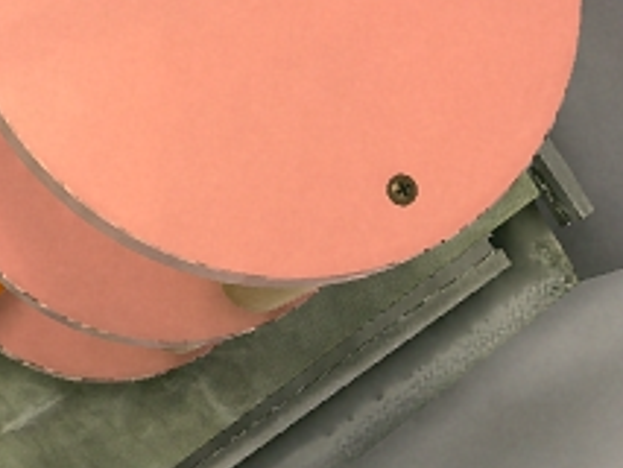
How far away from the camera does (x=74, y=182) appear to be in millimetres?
410

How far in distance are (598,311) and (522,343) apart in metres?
0.067

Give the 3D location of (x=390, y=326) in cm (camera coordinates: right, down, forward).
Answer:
(4.2, 4.9, 83.0)

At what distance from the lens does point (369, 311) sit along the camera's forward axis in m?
0.807

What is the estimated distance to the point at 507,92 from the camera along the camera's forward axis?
0.449 meters

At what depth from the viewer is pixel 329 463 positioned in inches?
33.89

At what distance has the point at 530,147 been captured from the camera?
448 mm

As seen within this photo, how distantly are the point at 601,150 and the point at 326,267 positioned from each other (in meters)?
0.432

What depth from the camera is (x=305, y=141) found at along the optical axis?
16.91 inches

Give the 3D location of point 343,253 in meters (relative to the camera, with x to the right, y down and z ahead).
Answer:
(0.009, 0.005, 0.427)

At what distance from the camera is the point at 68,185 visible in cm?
41.0

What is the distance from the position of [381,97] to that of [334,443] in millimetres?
453

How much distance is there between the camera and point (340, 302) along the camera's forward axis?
0.804 meters

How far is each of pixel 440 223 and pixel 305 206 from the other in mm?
39

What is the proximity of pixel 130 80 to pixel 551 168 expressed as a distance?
1.568ft

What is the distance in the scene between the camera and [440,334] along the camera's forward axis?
0.891 m

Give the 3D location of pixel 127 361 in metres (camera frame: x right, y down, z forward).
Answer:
(-0.087, 0.060, 0.743)
